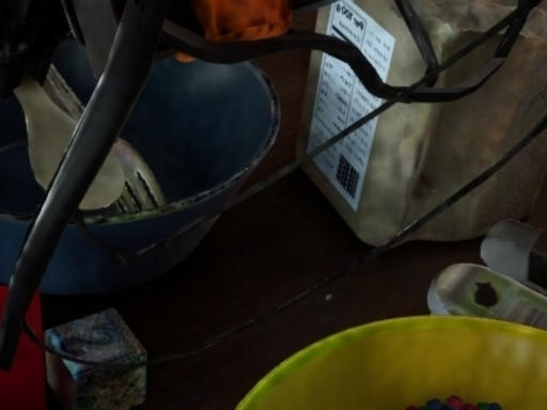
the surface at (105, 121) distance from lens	7.8 inches
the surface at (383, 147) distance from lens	15.5 inches
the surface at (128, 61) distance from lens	7.8 inches
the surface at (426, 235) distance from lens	17.0 inches
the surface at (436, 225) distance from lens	16.8 inches
